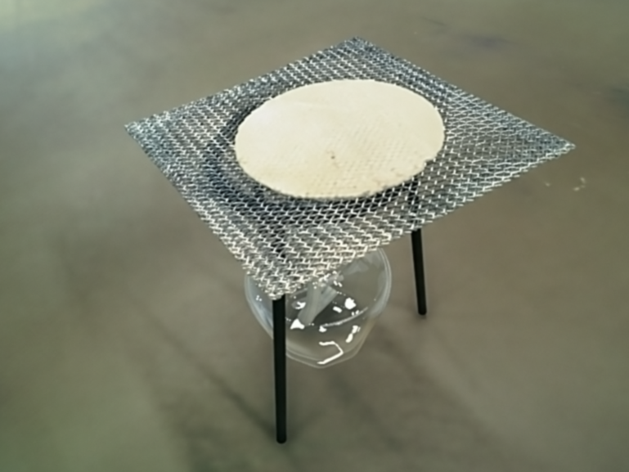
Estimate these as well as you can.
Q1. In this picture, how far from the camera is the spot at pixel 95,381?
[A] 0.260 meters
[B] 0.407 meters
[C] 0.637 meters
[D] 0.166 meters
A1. [A]

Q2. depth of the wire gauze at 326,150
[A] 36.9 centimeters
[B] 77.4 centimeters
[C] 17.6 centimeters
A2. [C]

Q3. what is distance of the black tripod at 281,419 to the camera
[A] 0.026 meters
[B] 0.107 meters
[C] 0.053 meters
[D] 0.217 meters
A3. [D]

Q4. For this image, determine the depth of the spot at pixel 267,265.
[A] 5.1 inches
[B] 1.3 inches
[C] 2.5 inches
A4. [A]

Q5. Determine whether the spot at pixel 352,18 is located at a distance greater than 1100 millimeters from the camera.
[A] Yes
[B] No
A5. [B]

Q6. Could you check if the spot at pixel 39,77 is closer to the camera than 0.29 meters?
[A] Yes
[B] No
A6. [B]

